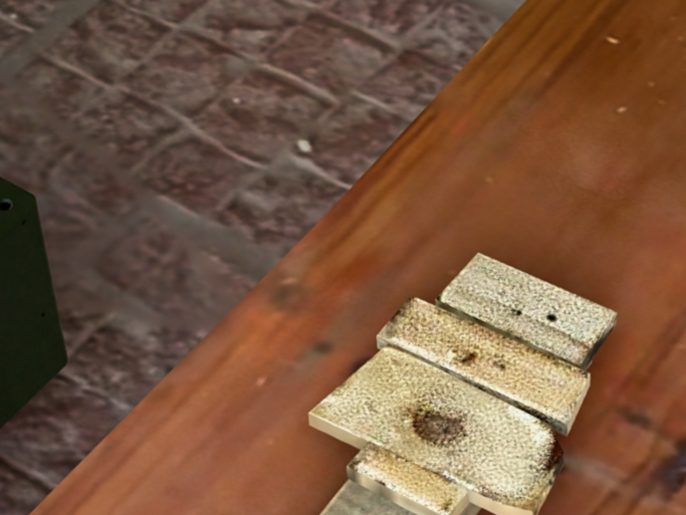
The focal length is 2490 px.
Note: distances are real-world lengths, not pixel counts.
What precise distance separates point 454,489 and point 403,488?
21mm

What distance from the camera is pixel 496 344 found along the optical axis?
3.499 feet

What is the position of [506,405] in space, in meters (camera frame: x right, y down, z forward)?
(0.069, 0.062, 1.043)

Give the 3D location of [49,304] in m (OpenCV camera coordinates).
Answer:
(-0.235, 0.037, 1.991)

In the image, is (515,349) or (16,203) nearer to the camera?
(515,349)

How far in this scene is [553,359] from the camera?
1.059 m

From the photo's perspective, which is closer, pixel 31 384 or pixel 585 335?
pixel 585 335

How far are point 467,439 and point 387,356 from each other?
0.057 metres

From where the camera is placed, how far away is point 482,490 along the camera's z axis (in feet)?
3.327

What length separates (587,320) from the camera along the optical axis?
107.3 cm

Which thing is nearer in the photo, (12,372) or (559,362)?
(559,362)

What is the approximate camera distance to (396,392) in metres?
1.051

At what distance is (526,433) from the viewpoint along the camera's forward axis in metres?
1.033

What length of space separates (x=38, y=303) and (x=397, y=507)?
99.3 centimetres

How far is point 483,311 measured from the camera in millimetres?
1079

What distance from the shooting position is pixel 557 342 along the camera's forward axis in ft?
3.496

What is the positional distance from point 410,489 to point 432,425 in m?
0.034

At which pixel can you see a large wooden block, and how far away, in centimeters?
(489,430), 103.5 centimeters

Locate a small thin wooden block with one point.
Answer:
(376, 459)
